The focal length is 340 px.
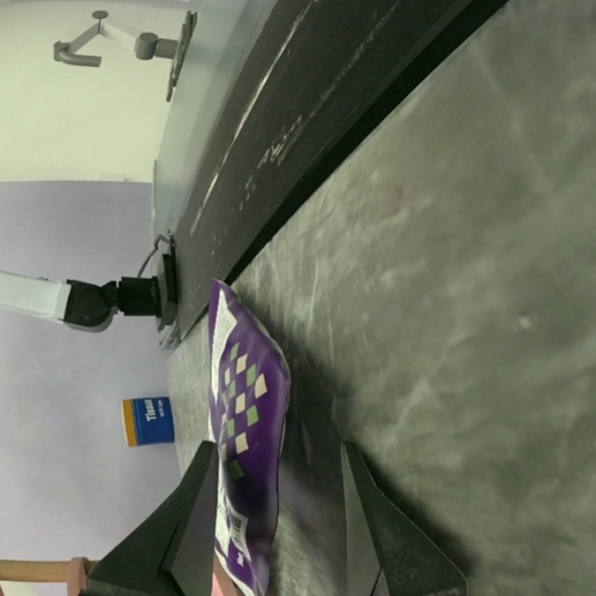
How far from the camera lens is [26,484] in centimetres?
52.9

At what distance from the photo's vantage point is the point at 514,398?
0.240 feet

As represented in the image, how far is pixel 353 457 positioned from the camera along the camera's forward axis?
0.392 ft

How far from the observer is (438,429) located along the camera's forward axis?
3.74 inches

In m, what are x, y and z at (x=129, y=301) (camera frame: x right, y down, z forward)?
(-0.246, 0.006, 0.459)

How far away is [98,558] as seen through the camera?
1.806 ft

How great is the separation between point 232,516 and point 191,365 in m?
0.32

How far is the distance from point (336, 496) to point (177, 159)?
0.53 m

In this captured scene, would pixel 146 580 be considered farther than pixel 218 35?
No

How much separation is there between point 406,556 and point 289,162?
0.556 feet

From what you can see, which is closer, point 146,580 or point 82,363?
point 146,580

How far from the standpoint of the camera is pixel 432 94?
0.09 metres

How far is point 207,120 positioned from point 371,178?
0.29 metres

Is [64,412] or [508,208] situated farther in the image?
[64,412]

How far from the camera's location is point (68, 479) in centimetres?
58.0

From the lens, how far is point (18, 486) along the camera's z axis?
0.52m

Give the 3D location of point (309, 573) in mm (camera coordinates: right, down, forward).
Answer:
(8, 171, 164)

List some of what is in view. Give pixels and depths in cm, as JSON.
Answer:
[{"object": "roll", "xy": [139, 419], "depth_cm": 60.0}, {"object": "flat purple candy bag", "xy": [245, 375], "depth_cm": 13.6}]
